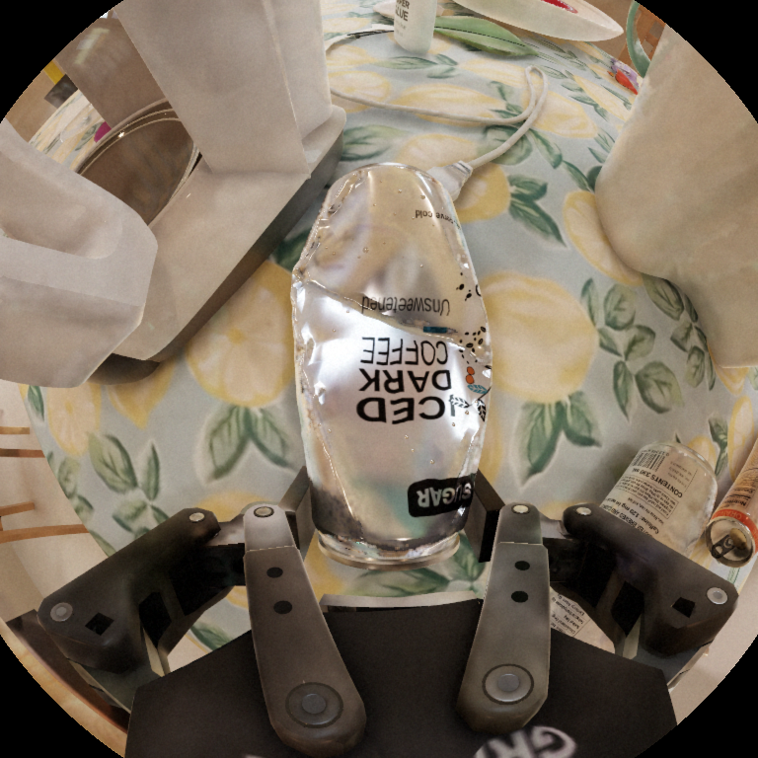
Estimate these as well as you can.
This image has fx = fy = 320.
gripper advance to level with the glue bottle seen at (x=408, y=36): 7.8 centimetres.
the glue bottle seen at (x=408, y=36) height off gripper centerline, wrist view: Up: 35.6 centimetres.
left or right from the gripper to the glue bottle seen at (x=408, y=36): Right.
